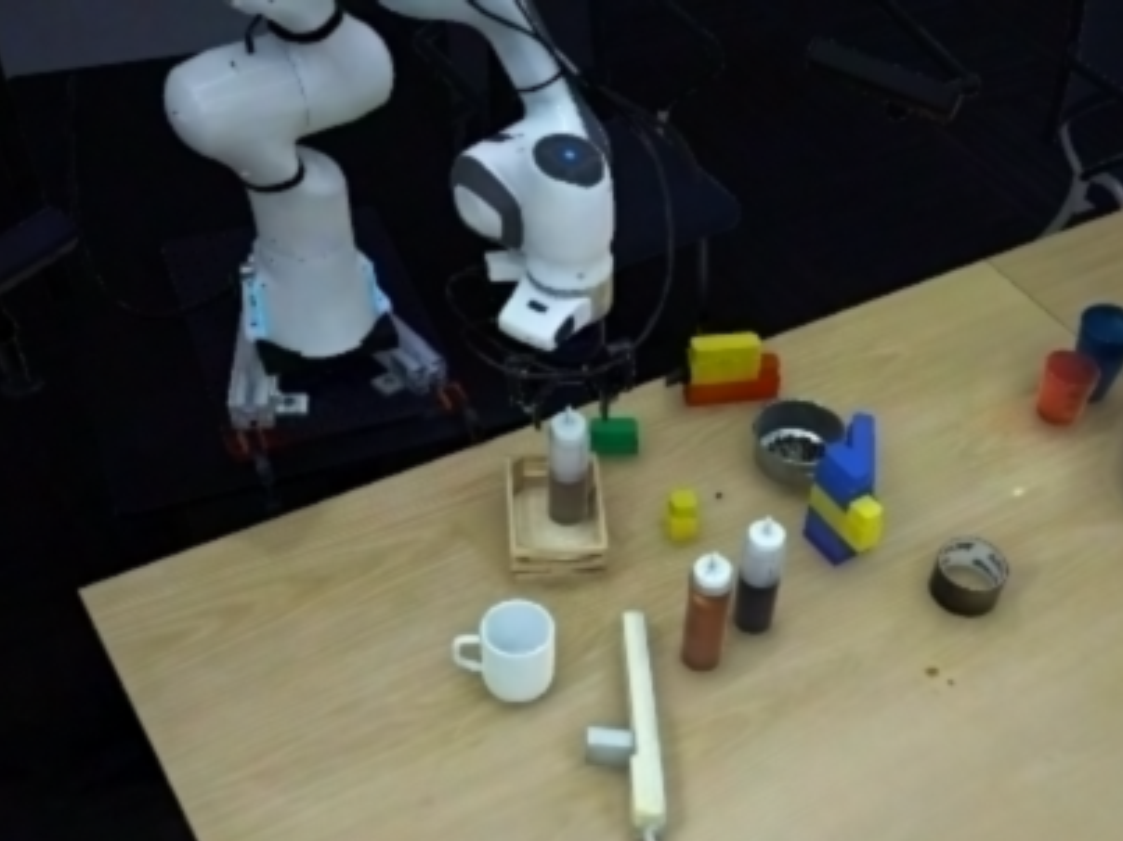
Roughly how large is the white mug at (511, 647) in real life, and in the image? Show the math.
Actual size ≈ 10.3 cm
Edges: (482, 618), (548, 684)
Apparent size = √((548 − 482)² + (684 − 618)²) = 93 px
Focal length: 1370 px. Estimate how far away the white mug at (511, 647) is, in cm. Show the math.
Depth = focal length × actual size / apparent size = 1370 × 10.3 / 93 = 151.7 cm
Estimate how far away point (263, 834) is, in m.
1.368
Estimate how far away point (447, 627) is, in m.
1.563
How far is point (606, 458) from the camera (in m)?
1.771
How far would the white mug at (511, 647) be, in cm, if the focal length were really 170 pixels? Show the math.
Depth = focal length × actual size / apparent size = 170 × 10.3 / 93 = 18.8 cm
